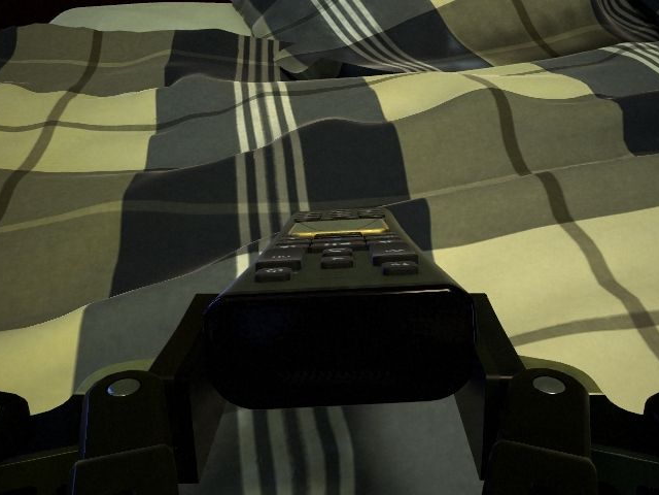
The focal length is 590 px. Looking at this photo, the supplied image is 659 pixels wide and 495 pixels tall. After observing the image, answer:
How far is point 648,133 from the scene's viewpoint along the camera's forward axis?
0.38 meters

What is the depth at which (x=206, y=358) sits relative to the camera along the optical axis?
0.11 metres

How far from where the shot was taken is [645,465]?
0.08 m

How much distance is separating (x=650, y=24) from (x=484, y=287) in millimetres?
520

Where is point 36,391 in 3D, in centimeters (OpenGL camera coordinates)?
(-10.7, -5.3, -22.2)

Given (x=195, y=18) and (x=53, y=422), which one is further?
(x=195, y=18)

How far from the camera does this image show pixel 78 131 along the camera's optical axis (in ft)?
1.44

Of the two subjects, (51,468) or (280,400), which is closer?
(51,468)

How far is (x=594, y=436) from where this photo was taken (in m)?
0.09

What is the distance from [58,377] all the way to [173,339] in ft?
0.45

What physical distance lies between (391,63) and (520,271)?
1.029ft

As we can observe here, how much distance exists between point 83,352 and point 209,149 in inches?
8.28

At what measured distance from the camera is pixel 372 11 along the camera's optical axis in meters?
0.62

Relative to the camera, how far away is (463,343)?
10.9cm

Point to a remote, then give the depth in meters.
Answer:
(348, 288), 0.112 meters

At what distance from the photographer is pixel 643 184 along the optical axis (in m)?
0.33

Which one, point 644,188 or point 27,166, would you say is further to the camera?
point 27,166

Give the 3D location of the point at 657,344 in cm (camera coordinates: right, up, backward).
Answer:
(13.8, -4.1, -24.6)
